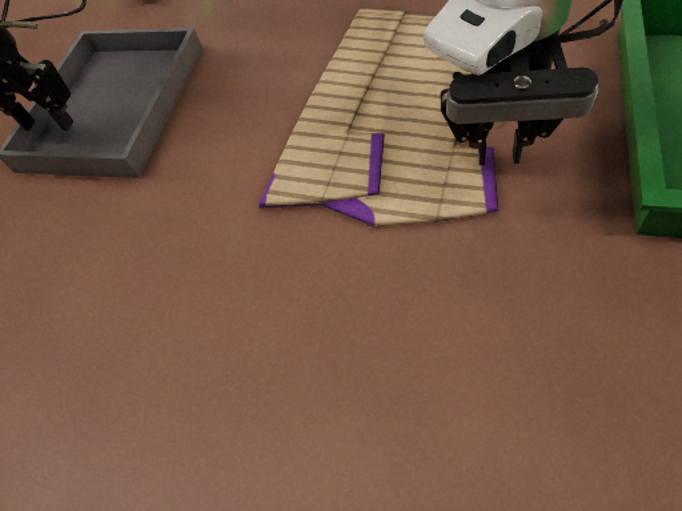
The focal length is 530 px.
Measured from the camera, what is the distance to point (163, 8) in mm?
969

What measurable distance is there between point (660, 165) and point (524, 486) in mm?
341

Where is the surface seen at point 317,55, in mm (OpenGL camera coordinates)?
(-36, 313, -824)

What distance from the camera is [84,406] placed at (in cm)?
56.0

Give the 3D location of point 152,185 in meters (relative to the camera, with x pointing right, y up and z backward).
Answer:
(-0.259, 0.096, -0.724)

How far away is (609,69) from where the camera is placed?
2.326 ft

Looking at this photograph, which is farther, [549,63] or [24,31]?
[24,31]

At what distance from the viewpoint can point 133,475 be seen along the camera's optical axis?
512mm

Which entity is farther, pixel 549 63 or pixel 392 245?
pixel 392 245

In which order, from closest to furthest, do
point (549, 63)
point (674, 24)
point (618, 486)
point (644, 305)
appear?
point (618, 486)
point (549, 63)
point (644, 305)
point (674, 24)

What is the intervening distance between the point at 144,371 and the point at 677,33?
2.650 ft

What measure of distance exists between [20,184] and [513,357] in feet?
2.338

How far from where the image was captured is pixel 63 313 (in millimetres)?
630

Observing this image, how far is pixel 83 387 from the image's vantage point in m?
0.572

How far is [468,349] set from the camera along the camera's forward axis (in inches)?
20.83

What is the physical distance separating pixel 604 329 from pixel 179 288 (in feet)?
1.522

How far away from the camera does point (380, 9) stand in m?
0.847

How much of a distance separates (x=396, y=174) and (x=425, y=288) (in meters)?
0.163

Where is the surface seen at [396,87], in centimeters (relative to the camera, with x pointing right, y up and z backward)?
(7.8, 23.9, -74.8)

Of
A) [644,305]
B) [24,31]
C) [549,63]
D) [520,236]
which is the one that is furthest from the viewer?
[24,31]

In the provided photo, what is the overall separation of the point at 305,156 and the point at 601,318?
1.313 ft

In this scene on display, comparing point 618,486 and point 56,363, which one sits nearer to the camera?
point 618,486

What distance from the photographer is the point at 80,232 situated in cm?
69.8
